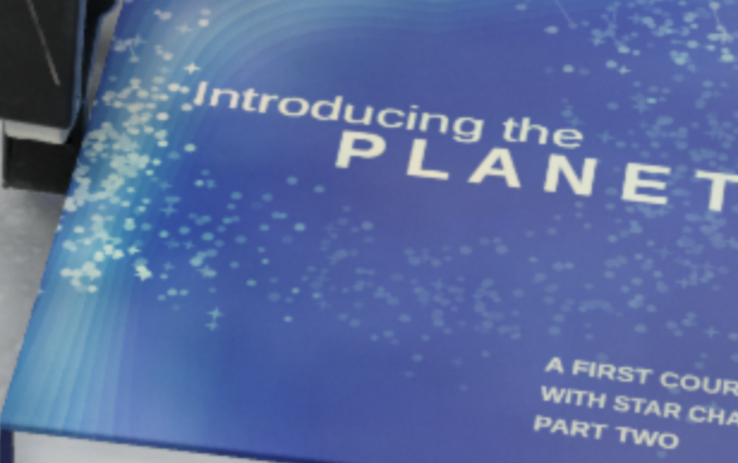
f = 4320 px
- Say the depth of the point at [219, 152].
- roughly 118.9 cm
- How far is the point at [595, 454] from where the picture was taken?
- roughly 110.7 cm
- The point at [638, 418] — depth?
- roughly 111.7 cm
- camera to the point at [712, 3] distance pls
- roughly 124.0 cm
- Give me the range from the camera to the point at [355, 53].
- roughly 122.1 cm
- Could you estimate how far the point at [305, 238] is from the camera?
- roughly 116.4 cm
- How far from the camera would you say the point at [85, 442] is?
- roughly 111.6 cm
